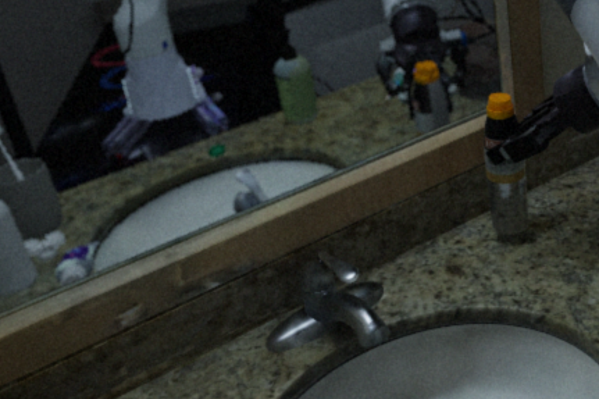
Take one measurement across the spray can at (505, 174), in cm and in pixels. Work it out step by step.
Actual size ≈ 5.1 cm
Edge pixels: (486, 176), (525, 172)
Size in pixels = √((525 − 486)² + (176 − 172)²) = 39 px
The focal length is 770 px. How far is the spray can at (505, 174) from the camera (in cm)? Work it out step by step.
Depth = focal length × actual size / size in pixels = 770 × 5.1 / 39 = 100.7 cm
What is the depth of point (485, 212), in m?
1.131
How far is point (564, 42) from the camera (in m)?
1.147
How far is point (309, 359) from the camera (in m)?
0.903
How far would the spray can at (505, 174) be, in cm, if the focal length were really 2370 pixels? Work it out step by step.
Depth = focal length × actual size / size in pixels = 2370 × 5.1 / 39 = 309.9 cm
